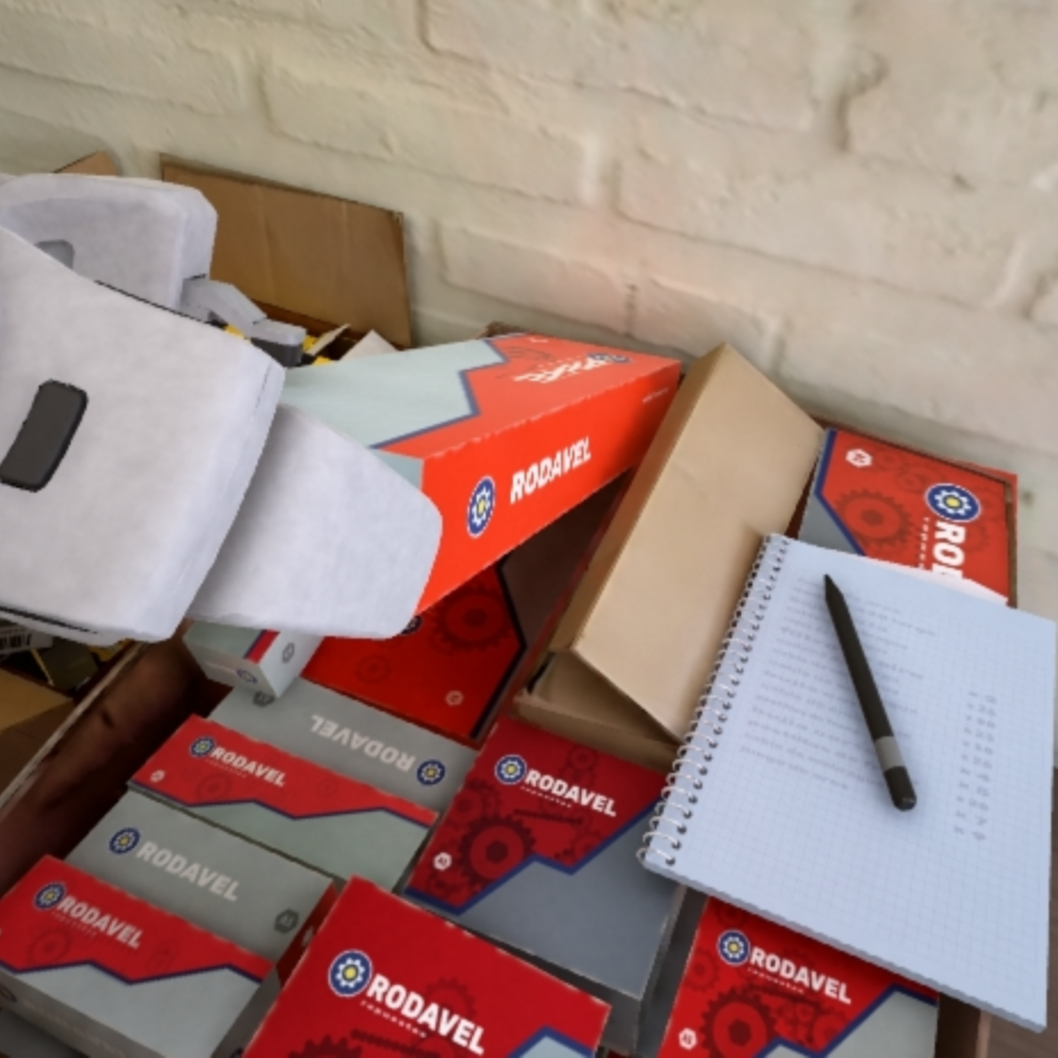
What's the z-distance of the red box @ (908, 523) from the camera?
571mm
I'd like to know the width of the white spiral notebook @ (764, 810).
166mm
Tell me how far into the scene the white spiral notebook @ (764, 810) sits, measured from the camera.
412mm
